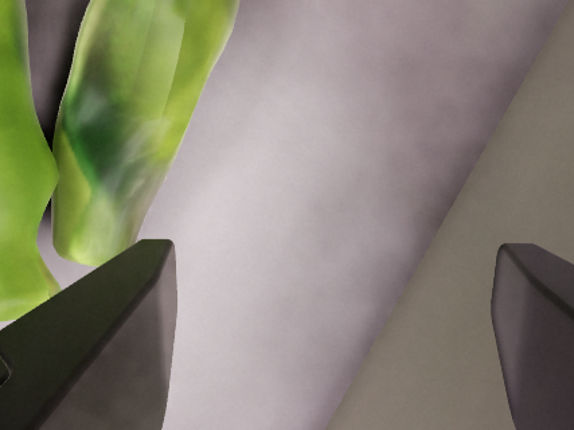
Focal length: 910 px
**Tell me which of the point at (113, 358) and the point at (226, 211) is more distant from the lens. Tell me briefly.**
Farther: the point at (226, 211)

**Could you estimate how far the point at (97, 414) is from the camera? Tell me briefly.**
Depth: 3.1 in.

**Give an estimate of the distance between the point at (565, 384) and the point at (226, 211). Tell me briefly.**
roughly 6.8 in

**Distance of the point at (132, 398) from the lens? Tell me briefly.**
Maybe 3.5 in.

